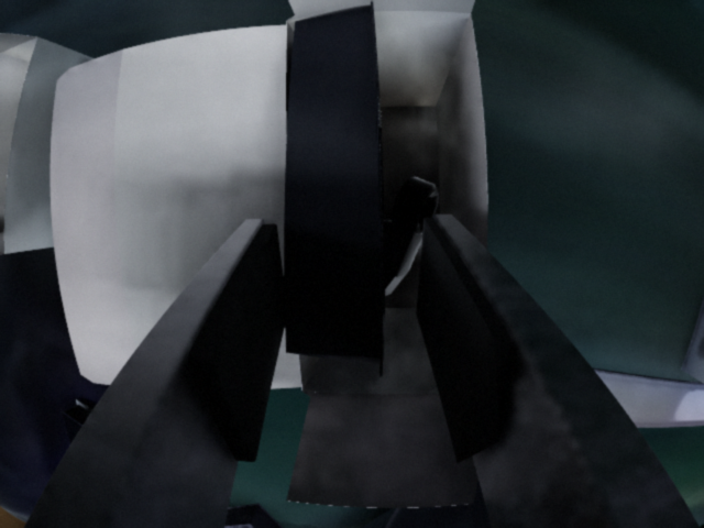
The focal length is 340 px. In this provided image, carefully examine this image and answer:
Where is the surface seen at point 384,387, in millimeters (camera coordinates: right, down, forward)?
(9, 35, 89)

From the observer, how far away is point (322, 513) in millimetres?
207

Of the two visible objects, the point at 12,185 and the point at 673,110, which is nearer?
the point at 12,185

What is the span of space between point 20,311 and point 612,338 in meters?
0.433

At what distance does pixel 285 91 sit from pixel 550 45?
0.545ft

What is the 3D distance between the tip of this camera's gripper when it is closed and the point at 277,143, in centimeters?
3.5

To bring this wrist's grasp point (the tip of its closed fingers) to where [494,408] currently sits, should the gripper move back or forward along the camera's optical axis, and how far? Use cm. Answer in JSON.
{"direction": "back", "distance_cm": 4.0}

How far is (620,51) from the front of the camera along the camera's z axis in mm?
132

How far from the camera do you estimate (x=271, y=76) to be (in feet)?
0.240

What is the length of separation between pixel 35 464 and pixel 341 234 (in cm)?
37.4

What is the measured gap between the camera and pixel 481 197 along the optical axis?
3.15 inches

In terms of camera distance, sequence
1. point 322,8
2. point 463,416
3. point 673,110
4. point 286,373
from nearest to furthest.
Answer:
1. point 463,416
2. point 322,8
3. point 286,373
4. point 673,110

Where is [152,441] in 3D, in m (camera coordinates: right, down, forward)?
(-0.018, 0.016, 0.023)

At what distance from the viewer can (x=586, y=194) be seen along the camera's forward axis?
0.500 feet

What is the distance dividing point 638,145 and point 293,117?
205mm

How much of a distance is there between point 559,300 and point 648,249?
75 millimetres

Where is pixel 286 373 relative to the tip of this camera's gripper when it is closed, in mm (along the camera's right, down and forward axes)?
(-17, 29, 12)

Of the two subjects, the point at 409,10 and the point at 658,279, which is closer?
the point at 409,10

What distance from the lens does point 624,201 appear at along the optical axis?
0.150m

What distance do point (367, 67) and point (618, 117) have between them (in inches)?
7.00

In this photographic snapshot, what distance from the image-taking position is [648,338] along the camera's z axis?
16.1cm

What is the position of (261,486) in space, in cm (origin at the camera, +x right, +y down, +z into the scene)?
(-6.8, 16.8, 20.8)

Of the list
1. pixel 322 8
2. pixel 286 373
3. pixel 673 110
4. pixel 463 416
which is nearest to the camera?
pixel 463 416

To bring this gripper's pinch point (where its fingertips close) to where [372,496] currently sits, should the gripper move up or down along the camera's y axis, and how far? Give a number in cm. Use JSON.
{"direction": "down", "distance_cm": 4.6}

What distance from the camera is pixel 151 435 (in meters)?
0.023

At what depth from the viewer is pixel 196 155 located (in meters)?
0.074

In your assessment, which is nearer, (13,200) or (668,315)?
(13,200)
